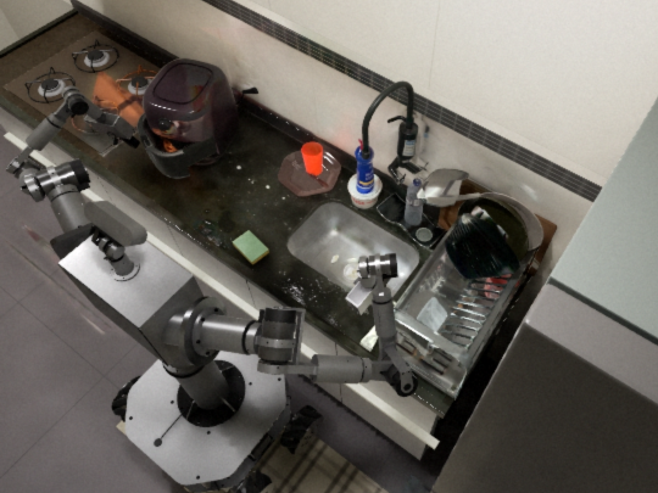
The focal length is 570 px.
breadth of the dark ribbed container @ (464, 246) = 0.16m
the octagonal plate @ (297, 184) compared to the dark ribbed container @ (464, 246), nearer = the dark ribbed container
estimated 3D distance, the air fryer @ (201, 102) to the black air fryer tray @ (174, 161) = 0.23m
